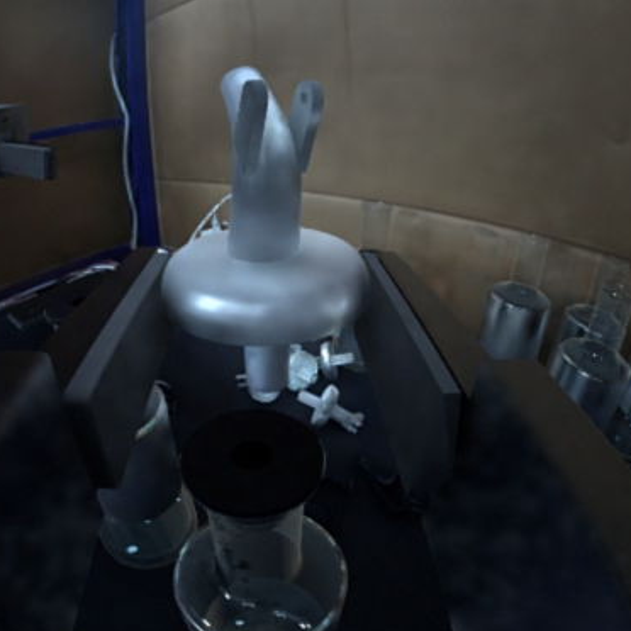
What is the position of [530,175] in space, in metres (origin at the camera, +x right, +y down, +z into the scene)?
(0.187, -0.122, 0.327)

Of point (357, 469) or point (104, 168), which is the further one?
point (104, 168)

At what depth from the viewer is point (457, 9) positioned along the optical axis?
0.976ft

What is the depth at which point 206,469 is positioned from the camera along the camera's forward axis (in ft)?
0.28

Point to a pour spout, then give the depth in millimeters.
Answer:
(282,299), 56 millimeters

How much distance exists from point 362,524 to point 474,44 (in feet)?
1.28

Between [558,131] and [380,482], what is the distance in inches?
12.22

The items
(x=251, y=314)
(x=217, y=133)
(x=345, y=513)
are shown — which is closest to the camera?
(x=251, y=314)

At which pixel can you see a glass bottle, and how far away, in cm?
[272,579], 9.9 cm

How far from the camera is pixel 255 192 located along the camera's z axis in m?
0.06

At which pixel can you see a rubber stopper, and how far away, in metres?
(248, 463), 0.099 metres

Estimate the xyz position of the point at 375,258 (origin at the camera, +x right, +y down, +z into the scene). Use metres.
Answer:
(0.010, -0.010, 0.073)

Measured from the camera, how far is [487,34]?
0.29 metres

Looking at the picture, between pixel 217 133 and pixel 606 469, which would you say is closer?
pixel 606 469

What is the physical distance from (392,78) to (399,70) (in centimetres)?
1.2

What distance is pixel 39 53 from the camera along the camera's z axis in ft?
1.56

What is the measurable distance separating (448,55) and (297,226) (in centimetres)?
36.3

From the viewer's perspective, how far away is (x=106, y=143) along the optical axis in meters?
0.63

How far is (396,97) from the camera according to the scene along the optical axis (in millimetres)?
375

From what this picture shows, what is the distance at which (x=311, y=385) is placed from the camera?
37.9cm
